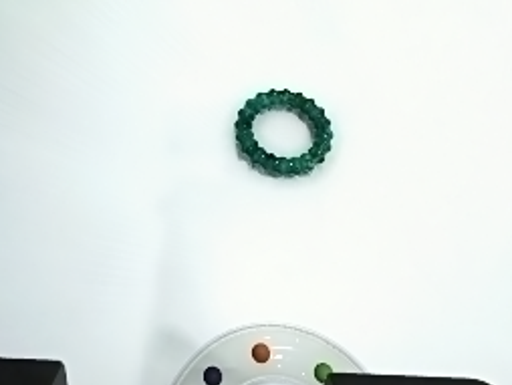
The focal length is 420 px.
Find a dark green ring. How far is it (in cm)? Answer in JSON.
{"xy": [252, 109], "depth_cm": 27.7}
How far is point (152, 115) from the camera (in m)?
0.284
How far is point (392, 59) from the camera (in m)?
0.315
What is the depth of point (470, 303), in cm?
23.6
